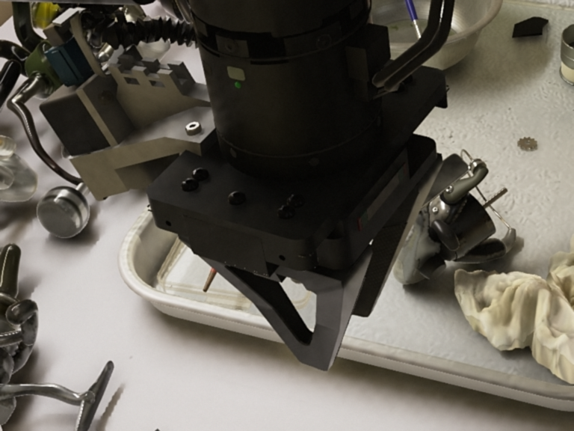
Estimate the distance between the camera and the small black scrap at [519, 31].
[1] 92.3cm
[2] 177.5cm
1
Check: the blue handled brush at [408, 4] nearer than 49cm to camera?
[1] No
[2] Yes
1
Of point [99, 141] and point [356, 57], which lies nearer to the camera?
[1] point [99, 141]
[2] point [356, 57]
2
Using depth, how far is the blue handled brush at [408, 4] from the small black scrap at [519, 31]?
[1] 4.3cm
[2] 8.8cm
2
In this photo, does point [257, 90] lie less than 30cm from the point the shot was taken from?
[1] Yes
[2] No
2
Depth reading at point [303, 61]?
[1] 73.1cm
[2] 144.7cm
[3] 36.9cm
3
Depth reading at point [47, 370]?
[1] 164.3cm
[2] 108.2cm
[3] 71.3cm
3
